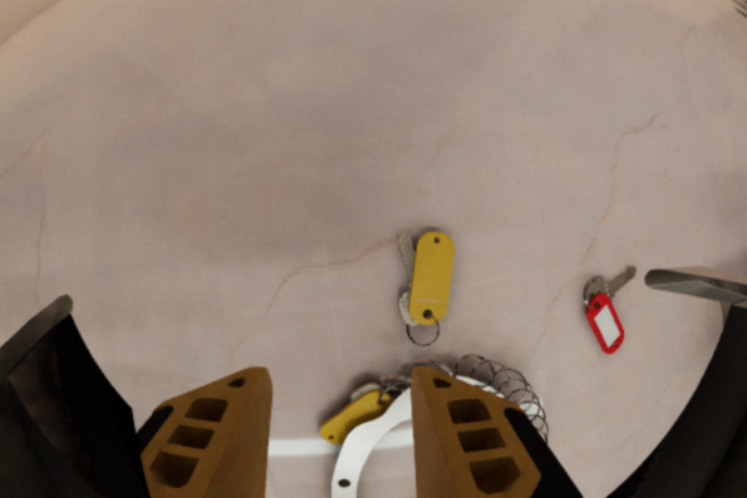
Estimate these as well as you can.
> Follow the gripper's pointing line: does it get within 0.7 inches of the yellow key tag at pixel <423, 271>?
no
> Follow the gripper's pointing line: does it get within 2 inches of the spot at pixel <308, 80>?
no
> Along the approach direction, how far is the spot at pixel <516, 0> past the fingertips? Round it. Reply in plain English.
The spot at pixel <516, 0> lies ahead of the gripper tips, along the gripper axis, by 7 inches.
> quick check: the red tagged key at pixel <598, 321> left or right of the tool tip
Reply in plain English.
Relative to the gripper, the red tagged key at pixel <598, 321> is on the right.
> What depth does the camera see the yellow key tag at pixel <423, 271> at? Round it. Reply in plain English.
The scene depth at the yellow key tag at pixel <423, 271> is 7 inches.
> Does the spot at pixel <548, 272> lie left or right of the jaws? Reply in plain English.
To reach the spot at pixel <548, 272>, the hand has to go right.
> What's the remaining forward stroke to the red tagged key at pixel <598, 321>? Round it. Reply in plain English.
Looking down the gripper's axis, the fingertips are behind the red tagged key at pixel <598, 321> by 2 inches.
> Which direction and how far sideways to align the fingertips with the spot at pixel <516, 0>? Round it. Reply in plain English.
Measured sideways from the fingers, the position of the spot at pixel <516, 0> is 5 inches right.
